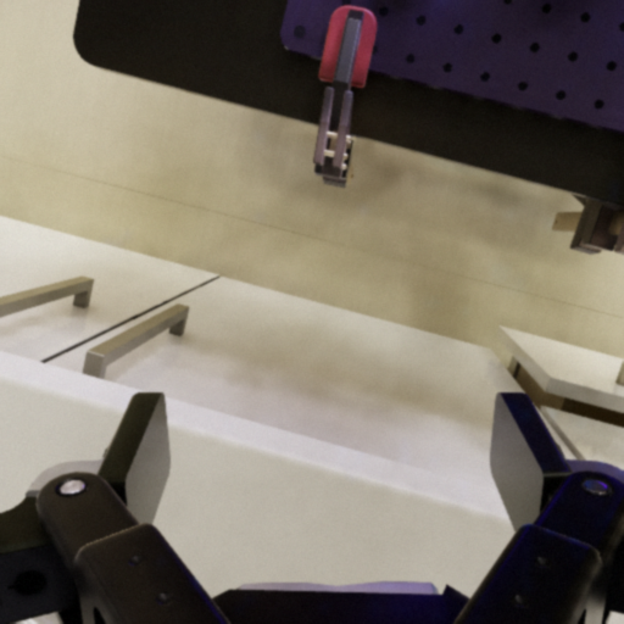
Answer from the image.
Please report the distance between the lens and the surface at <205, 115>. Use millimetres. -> 1215 millimetres
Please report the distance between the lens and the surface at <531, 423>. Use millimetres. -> 149 millimetres
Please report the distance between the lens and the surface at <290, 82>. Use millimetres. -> 485 millimetres
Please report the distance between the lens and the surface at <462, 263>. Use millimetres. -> 1216 millimetres
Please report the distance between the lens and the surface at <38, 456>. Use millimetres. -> 421 millimetres
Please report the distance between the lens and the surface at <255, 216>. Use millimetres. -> 1235 millimetres
